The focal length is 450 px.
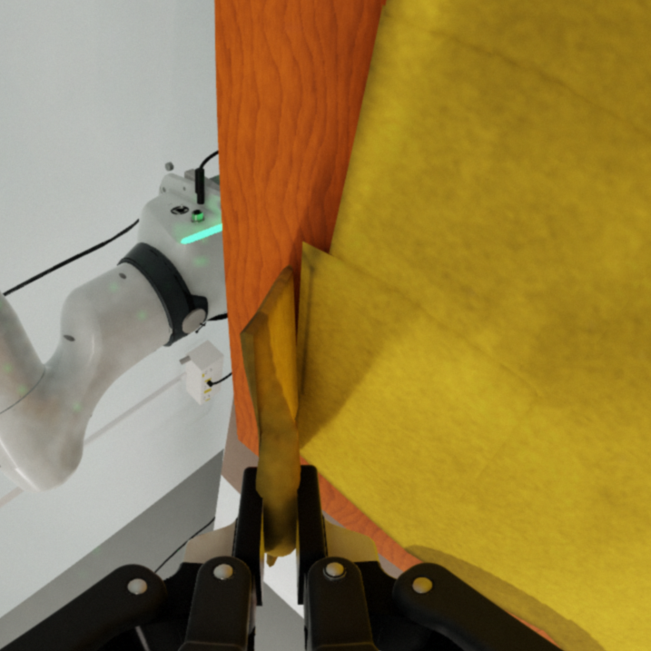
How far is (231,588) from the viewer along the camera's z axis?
79 millimetres

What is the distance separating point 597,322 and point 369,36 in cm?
9.0

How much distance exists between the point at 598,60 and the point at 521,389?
0.09 metres

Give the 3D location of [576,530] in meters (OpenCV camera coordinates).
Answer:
(0.087, 0.068, 0.124)

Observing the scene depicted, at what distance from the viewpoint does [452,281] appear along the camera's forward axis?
0.380 feet

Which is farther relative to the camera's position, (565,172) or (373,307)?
(373,307)

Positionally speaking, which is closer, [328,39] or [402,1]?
[402,1]

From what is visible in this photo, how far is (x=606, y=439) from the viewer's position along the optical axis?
10.4 centimetres

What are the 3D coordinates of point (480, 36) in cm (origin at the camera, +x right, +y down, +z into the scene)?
(3.4, -6.1, 7.8)

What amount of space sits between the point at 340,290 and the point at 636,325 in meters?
0.09

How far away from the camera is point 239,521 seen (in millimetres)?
103

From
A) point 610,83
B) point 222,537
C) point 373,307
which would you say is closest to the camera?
point 610,83

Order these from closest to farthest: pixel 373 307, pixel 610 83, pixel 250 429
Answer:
pixel 610 83, pixel 373 307, pixel 250 429

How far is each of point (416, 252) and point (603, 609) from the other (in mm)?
159

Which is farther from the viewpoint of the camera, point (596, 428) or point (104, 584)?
point (596, 428)

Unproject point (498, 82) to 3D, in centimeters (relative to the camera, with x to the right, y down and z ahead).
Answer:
(3.8, -5.2, 8.1)

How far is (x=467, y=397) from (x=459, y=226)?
5.4cm

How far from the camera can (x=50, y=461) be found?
37.7cm

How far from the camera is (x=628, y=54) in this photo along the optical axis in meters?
0.06

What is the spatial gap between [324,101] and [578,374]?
10.1 cm

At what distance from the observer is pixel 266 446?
0.387ft

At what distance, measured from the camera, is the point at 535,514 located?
134mm

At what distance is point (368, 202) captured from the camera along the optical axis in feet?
0.40
